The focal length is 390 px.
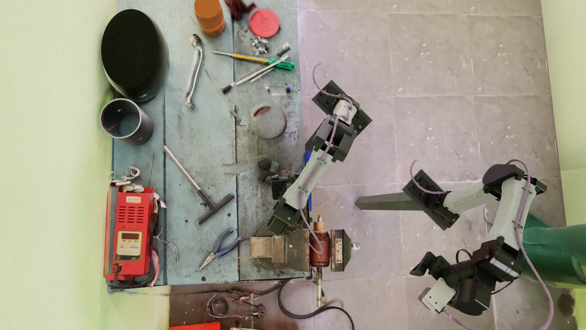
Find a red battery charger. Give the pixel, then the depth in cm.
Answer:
[138, 231], 125.0 cm

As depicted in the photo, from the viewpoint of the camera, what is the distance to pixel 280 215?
1.050 meters

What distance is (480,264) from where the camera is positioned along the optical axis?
85.9 centimetres

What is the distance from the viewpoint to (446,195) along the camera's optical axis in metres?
1.236

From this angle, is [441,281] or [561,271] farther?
[561,271]

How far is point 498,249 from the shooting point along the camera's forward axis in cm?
84.3

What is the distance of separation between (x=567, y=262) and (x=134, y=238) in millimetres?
2108

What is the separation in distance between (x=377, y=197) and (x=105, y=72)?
1367 mm

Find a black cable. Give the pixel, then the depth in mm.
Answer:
[346, 313], 2195 mm

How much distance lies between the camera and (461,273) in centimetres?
92.5

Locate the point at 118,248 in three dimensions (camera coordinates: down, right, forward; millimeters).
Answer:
(264, -555, 1239)

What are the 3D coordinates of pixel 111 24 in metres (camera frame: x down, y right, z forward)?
(-0.436, -0.563, 1.211)

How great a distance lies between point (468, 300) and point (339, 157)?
428mm

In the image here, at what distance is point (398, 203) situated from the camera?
1.673 meters

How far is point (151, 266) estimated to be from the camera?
1.282 meters

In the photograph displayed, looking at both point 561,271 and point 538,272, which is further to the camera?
point 538,272

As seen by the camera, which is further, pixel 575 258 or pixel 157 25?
pixel 575 258

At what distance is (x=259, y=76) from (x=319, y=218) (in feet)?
1.817

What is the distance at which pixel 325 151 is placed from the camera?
961mm
